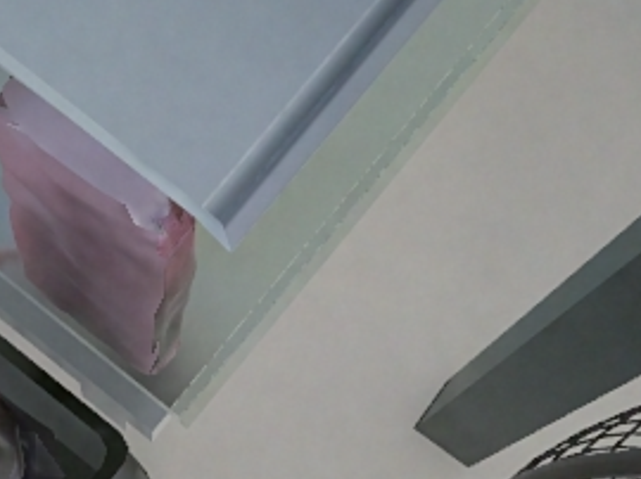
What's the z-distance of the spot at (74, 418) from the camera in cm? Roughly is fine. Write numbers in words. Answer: One hundred eight centimetres.
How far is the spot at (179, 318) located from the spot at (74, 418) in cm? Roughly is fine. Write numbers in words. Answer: Eleven centimetres.
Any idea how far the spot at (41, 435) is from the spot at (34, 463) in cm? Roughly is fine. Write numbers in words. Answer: Two centimetres.
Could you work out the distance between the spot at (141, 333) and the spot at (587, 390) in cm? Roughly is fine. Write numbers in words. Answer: Twenty-six centimetres.
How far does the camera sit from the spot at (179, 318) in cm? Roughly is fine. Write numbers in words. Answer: One hundred three centimetres.
